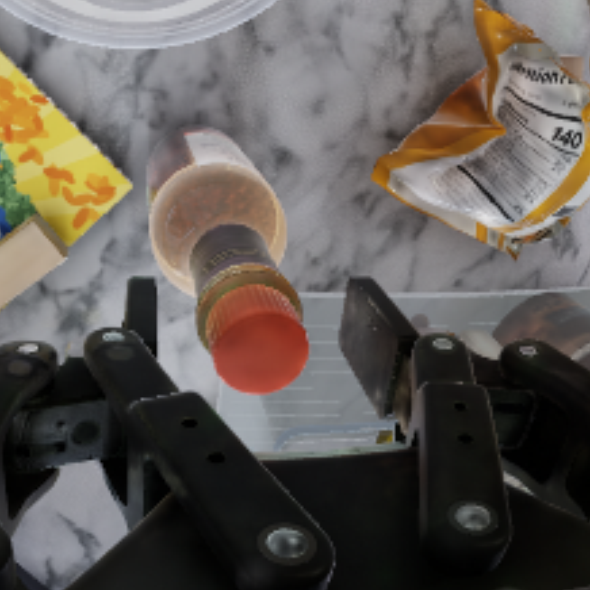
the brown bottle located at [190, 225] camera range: 200 mm
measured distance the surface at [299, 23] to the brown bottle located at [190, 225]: 143 mm
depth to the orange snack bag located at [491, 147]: 291 mm
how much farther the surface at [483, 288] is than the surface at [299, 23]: 89 mm
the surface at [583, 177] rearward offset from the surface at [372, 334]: 116 mm
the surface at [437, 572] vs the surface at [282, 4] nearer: The surface at [437, 572]
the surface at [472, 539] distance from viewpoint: 77 mm
